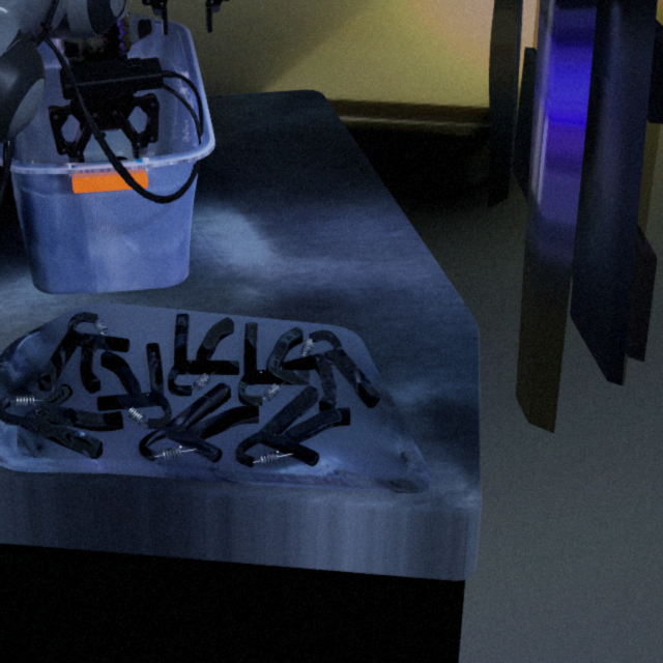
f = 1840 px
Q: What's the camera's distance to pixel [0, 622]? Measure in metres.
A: 2.26 m
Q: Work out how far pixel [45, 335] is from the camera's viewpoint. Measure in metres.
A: 2.30 m
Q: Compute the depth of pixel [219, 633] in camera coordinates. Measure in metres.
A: 2.23 m
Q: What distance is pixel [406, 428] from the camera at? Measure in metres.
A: 2.16 m
